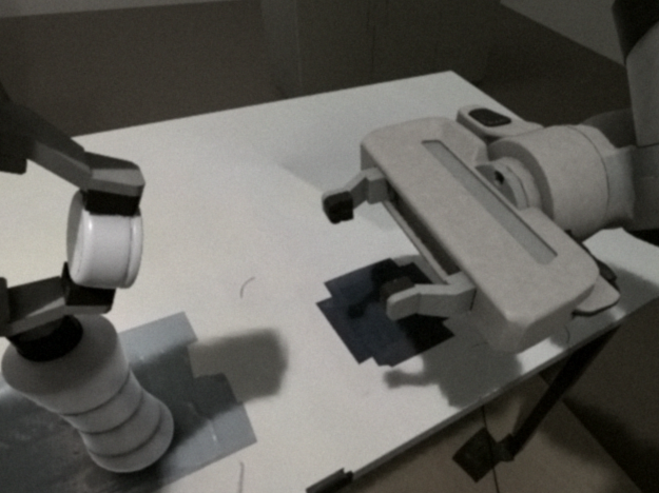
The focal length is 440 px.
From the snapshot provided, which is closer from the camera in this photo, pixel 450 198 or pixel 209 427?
pixel 450 198

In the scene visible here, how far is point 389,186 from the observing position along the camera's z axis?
32.1cm

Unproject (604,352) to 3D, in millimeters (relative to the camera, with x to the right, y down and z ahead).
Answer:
(937, 357, 1331)

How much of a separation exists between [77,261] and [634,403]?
4.997ft

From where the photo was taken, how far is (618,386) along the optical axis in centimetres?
123.6

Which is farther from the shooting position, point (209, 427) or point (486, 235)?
point (209, 427)

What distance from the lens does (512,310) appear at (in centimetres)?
21.3

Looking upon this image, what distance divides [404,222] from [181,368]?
0.978 feet

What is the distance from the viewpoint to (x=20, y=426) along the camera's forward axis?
437 millimetres

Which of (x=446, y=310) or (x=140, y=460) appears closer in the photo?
(x=446, y=310)

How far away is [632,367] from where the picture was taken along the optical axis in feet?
4.212

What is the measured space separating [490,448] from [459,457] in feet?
0.314

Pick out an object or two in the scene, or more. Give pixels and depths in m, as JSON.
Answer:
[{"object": "white bottle", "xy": [93, 357], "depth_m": 0.307}]

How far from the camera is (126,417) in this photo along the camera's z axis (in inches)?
13.95

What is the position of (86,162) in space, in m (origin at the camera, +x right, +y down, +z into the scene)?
(-0.082, -0.027, 0.175)

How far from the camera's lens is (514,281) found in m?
0.226

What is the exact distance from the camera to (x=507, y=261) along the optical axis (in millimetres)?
237

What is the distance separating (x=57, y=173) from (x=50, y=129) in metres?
0.017
